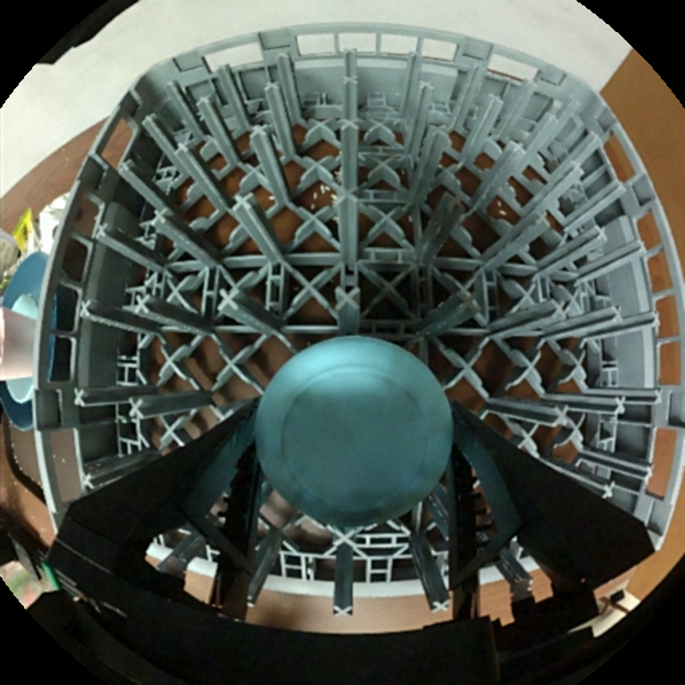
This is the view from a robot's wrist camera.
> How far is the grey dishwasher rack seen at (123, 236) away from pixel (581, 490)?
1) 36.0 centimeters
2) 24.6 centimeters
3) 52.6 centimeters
2
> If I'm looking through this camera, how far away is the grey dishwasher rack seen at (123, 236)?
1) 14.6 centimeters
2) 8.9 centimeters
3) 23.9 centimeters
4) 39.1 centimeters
1
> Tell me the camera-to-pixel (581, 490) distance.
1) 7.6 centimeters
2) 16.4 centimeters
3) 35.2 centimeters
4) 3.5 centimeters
4
